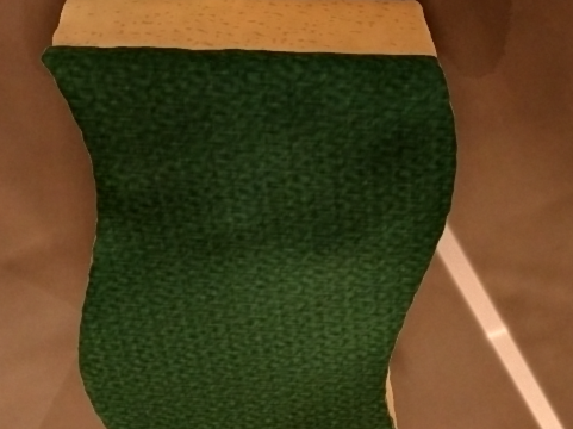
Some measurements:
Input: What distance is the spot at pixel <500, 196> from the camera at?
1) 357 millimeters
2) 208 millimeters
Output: 2
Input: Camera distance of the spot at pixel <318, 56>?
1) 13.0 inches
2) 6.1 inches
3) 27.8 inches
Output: 2
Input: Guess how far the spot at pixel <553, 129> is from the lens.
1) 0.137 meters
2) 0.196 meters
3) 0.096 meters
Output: 2
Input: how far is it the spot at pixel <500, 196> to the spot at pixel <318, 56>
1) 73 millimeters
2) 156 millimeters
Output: 1
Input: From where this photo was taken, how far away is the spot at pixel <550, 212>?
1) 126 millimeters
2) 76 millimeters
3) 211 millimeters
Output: 3
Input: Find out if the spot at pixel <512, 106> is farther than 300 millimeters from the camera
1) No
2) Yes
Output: 1
